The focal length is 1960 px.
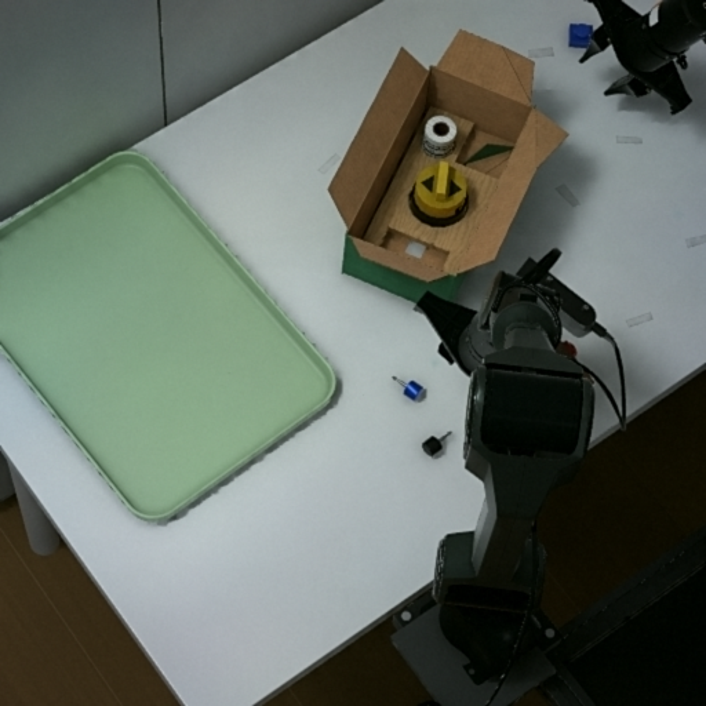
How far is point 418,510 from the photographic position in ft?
6.608

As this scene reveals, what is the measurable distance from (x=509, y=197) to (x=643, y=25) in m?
0.234

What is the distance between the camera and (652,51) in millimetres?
2078

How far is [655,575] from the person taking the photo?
1.991m

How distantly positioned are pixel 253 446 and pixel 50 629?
80.2cm

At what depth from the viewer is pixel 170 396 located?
80.80 inches

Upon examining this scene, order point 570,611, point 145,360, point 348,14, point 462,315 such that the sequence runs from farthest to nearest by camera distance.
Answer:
point 570,611 > point 348,14 > point 145,360 > point 462,315

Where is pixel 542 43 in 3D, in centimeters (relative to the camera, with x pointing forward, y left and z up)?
(227.5, -22.0, 36.0)

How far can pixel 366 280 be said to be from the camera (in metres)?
2.116

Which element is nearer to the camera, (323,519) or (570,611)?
(323,519)

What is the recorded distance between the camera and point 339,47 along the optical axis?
225.7 centimetres

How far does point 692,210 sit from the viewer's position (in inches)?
86.16

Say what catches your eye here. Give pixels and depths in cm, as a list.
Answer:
- green tray (95, 327): 208.2 cm
- carton (503, 142): 220.6 cm
- label roll (440, 148): 215.9 cm
- yellow disc (448, 188): 212.1 cm
- black ring (435, 221): 212.9 cm

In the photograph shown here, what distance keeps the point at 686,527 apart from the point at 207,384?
1021mm

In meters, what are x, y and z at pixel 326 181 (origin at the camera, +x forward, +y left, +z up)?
(2.179, 0.030, 0.191)

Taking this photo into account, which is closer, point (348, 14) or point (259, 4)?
point (259, 4)

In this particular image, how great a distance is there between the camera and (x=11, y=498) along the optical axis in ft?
9.163

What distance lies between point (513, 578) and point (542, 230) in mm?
556
